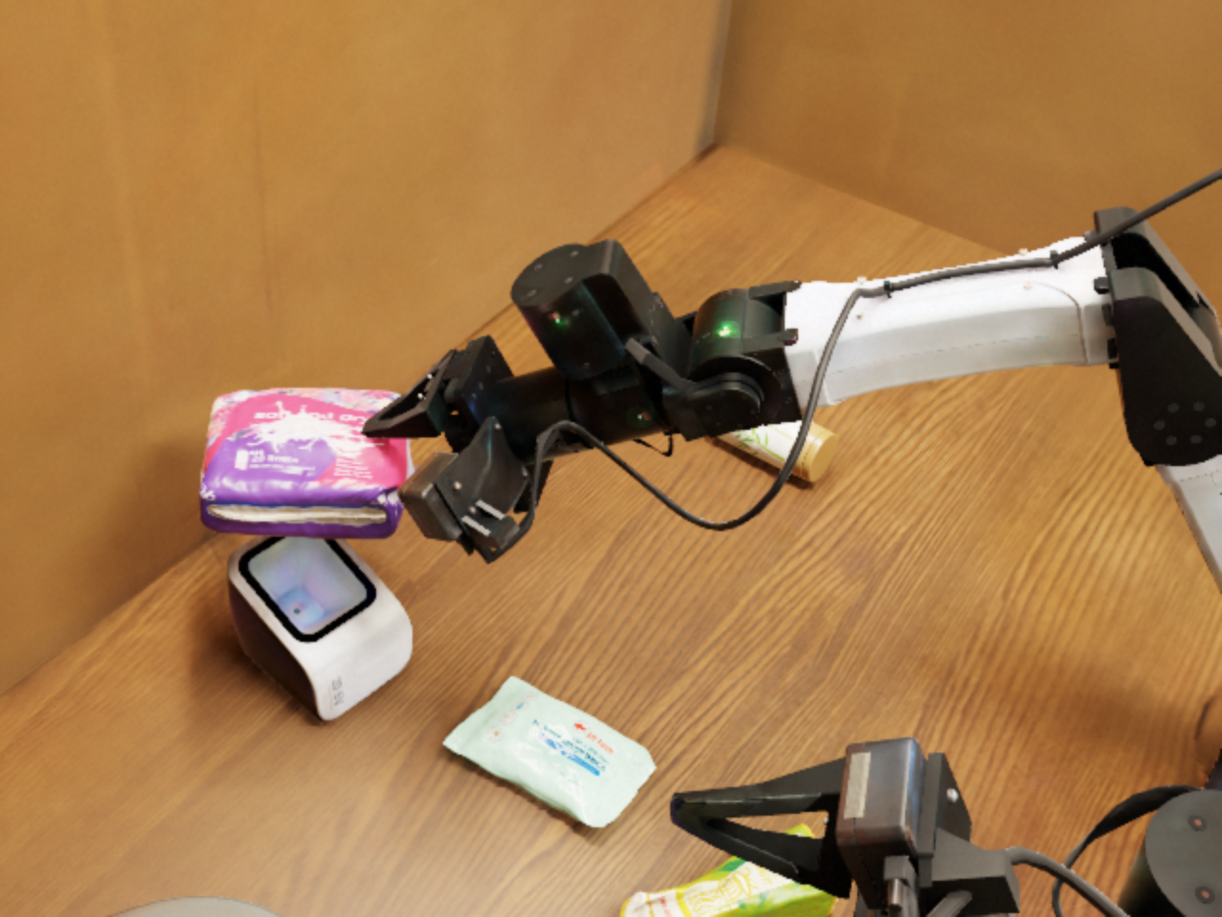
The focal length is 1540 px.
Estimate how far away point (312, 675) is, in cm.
106.2
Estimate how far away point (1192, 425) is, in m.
0.86
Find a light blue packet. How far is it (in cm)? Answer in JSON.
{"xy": [508, 746], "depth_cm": 106.7}
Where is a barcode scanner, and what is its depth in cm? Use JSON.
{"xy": [335, 629], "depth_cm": 108.3}
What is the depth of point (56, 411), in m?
1.01
